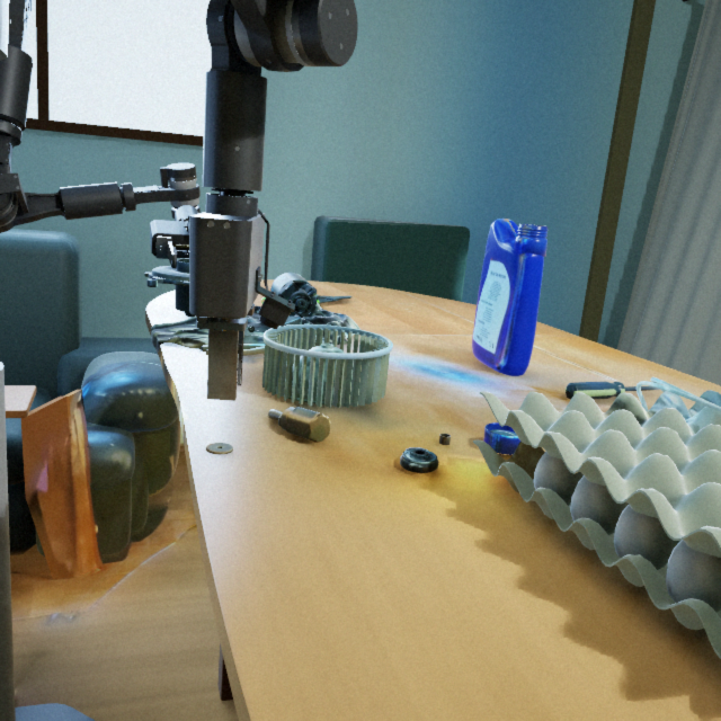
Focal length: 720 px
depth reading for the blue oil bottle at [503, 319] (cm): 98.9
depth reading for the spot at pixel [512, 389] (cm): 93.6
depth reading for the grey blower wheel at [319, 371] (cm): 77.9
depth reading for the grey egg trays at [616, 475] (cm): 46.7
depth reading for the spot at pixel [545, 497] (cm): 51.9
